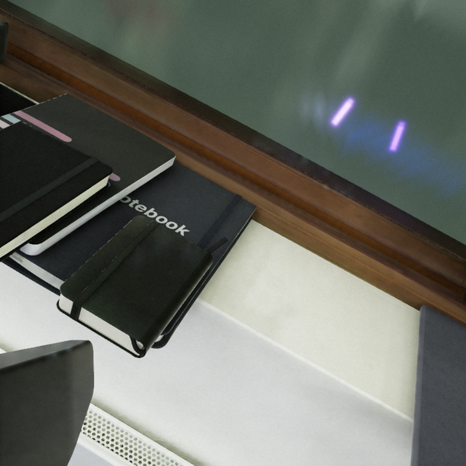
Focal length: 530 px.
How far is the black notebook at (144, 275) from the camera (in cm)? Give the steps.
Actual size ≈ 6.9 cm
Endpoints: (103, 245), (183, 303)
Size in pixels = √((183 − 103)² + (303 − 245)²) = 99 px
Depth = focal length × actual size ÷ size in pixels = 530 × 6.9 ÷ 99 = 36.9 cm
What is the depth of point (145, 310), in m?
0.343
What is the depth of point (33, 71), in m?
0.563
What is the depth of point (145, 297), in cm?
35.2
